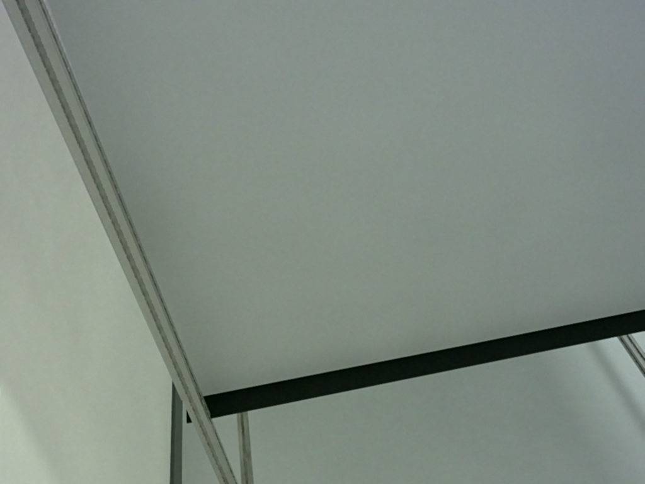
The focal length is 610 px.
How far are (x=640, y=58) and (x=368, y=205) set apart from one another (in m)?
0.449

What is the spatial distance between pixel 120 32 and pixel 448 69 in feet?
1.418

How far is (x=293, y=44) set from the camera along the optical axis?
78.8 cm

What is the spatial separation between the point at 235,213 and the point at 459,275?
0.436m

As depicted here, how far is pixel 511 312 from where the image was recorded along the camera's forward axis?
122.1 cm

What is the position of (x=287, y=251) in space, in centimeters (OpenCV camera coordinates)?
(-5.8, 1.5, 101.9)

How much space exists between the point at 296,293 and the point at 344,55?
44.3cm

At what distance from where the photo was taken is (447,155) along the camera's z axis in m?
0.944

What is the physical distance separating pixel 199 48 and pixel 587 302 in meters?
0.913

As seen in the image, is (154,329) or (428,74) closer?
(428,74)

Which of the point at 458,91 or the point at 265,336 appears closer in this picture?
the point at 458,91

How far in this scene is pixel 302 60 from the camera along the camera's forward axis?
80.4 cm

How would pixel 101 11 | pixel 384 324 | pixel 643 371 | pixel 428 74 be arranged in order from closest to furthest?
1. pixel 101 11
2. pixel 428 74
3. pixel 384 324
4. pixel 643 371

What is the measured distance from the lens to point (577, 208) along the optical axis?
3.489 feet

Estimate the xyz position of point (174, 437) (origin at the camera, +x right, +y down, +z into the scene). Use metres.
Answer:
(-0.449, 0.590, 1.854)

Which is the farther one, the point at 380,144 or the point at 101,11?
the point at 380,144

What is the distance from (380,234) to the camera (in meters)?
1.027

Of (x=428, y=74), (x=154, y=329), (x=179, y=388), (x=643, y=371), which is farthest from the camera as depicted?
(x=643, y=371)

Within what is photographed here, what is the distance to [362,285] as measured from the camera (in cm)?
110.2

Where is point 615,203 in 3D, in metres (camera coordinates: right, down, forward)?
(0.512, -0.067, 1.071)

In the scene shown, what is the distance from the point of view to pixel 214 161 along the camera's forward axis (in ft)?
2.895

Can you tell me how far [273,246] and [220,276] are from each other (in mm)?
109

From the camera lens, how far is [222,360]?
117.5 cm
